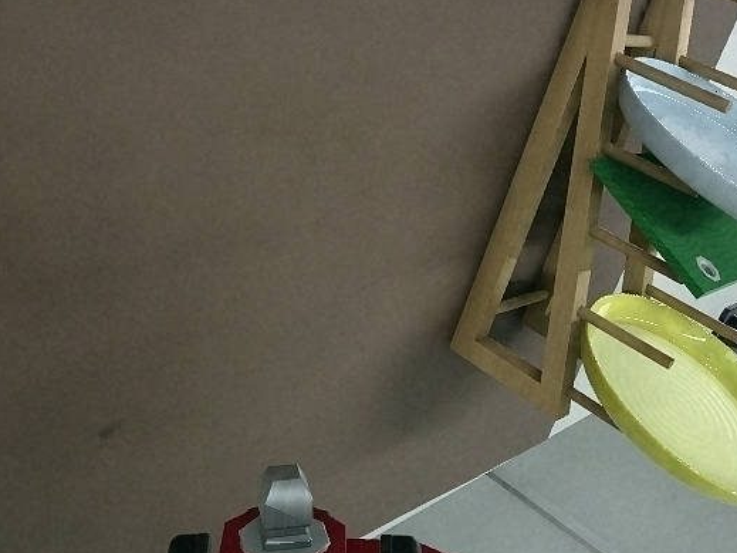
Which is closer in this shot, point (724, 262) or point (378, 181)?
point (378, 181)

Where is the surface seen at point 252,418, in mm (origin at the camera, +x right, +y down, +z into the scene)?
(-72, 87, 582)

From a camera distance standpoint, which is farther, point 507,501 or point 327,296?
point 507,501

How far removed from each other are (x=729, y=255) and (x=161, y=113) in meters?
0.41

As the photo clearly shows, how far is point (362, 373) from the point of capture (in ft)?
2.15

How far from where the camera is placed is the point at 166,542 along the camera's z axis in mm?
579

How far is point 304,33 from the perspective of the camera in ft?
1.48

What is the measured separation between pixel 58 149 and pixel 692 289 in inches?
15.50

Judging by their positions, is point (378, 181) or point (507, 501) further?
point (507, 501)

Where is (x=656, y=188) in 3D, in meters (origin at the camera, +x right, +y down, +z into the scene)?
(0.195, -0.060, 0.647)

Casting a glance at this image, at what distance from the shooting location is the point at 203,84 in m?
0.42

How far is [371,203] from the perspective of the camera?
563 mm

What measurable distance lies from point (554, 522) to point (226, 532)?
69.99 inches

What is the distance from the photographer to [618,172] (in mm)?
628

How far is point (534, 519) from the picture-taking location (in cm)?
187.4

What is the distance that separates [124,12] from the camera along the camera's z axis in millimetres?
371

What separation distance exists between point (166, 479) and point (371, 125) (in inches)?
9.25
